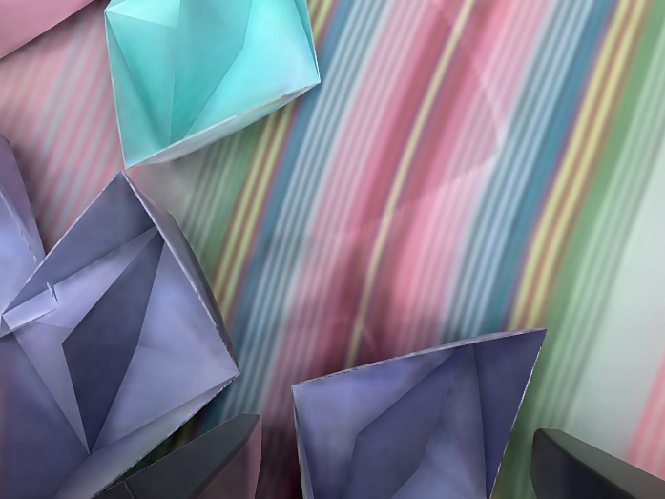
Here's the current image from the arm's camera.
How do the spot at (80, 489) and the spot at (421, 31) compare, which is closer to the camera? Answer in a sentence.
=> The spot at (80, 489) is closest.
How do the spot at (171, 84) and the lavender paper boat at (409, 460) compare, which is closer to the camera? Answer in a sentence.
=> The lavender paper boat at (409, 460) is closest.
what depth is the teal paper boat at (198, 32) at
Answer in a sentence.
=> Its depth is about 10.6cm.
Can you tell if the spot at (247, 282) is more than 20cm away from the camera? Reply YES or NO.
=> NO
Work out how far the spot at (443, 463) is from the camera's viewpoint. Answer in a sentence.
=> The depth is 11.2cm.
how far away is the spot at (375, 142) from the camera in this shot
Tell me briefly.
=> Looks like 11.9cm.
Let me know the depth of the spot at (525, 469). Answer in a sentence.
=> I'd estimate 11.5cm.
